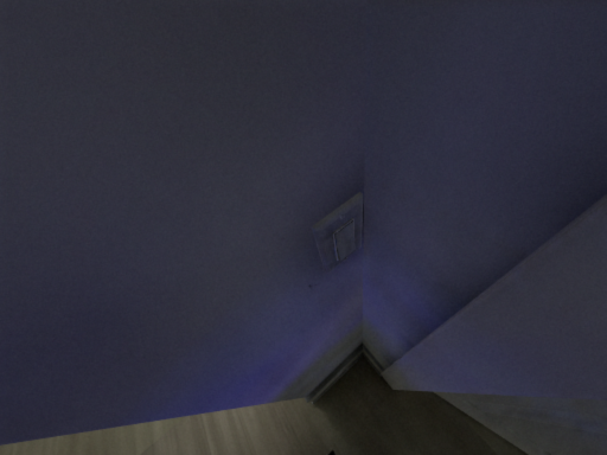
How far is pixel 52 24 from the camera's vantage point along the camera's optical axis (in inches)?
2.70

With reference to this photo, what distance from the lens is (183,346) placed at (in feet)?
0.678

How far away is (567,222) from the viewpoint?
0.357 feet

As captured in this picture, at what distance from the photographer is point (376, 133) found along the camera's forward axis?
0.177 meters

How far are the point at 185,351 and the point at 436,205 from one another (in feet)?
0.908

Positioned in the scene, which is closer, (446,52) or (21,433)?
(446,52)

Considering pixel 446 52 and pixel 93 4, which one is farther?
pixel 446 52

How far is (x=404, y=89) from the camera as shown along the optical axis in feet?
0.446

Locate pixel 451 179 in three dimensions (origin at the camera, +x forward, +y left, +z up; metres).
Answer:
(0.147, -0.105, 0.034)

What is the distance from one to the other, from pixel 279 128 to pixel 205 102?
4.6cm

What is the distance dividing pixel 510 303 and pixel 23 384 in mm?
331

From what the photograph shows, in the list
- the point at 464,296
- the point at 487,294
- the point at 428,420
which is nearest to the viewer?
the point at 487,294

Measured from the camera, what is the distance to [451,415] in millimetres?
943

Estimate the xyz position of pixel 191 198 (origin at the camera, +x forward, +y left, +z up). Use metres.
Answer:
(0.128, 0.069, 0.018)

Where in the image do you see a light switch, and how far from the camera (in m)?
[347, 237], 0.261 m

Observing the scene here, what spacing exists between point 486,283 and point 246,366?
1.117 feet

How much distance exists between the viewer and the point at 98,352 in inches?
5.99

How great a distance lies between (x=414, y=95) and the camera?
0.133m
